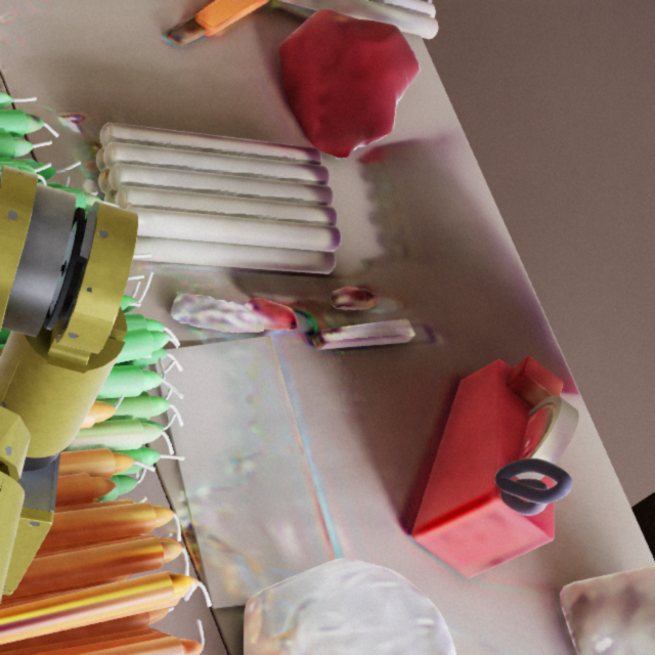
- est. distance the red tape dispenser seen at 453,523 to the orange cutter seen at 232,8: 0.6 meters
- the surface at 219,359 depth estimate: 1.5 meters
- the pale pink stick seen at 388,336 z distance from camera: 1.6 meters
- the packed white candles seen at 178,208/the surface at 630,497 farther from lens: the surface at 630,497
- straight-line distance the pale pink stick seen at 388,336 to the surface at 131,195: 0.3 meters
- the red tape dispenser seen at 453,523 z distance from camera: 1.5 meters
